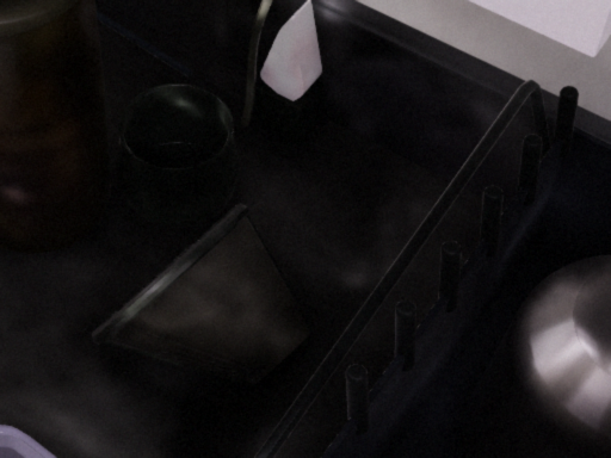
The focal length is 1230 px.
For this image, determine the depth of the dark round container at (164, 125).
818 millimeters
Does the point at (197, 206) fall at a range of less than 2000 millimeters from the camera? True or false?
true
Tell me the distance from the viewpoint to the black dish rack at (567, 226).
742 millimeters
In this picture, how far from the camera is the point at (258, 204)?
807 millimeters
